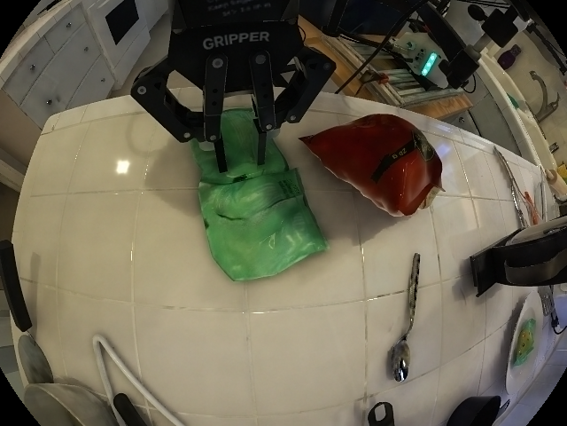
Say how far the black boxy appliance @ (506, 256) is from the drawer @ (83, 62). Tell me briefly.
Roughly 190.6 centimetres.
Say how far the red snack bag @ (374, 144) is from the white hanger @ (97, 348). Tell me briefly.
Roughly 31.6 centimetres.
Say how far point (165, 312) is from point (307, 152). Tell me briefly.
Roughly 21.2 centimetres.
